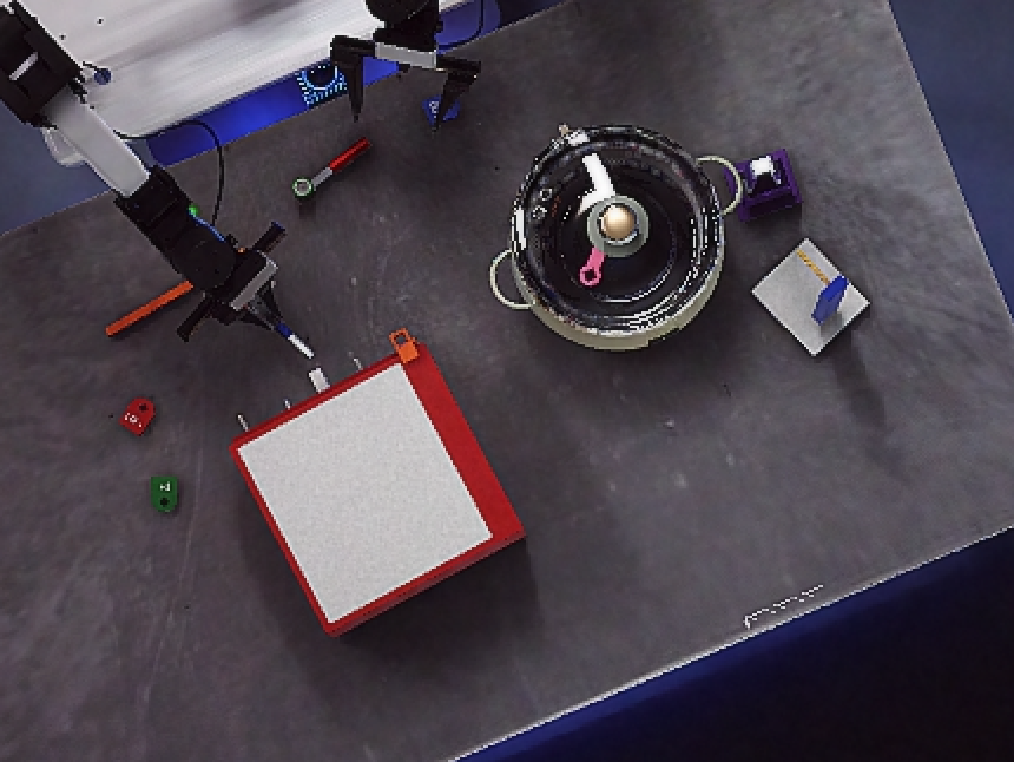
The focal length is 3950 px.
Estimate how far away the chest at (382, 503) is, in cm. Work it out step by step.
Actual size ≈ 28.0 cm
Endpoints: (313, 372), (428, 588)
Apparent size = √((428 - 313)² + (588 - 372)²) = 245 px
Depth = focal length × actual size / apparent size = 3950 × 28.0 / 245 = 451.4 cm
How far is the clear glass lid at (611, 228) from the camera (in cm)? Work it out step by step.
Actual size ≈ 23.8 cm
Endpoints: (511, 228), (721, 228)
Apparent size = 721 - 511 = 210 px
Depth = focal length × actual size / apparent size = 3950 × 23.8 / 210 = 447.7 cm
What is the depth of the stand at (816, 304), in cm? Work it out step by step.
Actual size ≈ 10.6 cm
Endpoints: (778, 264), (841, 330)
Apparent size = √((841 - 778)² + (330 - 264)²) = 91 px
Depth = focal length × actual size / apparent size = 3950 × 10.6 / 91 = 460.1 cm
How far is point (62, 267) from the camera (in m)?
4.609
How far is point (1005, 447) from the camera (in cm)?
460.0
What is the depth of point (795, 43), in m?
4.637
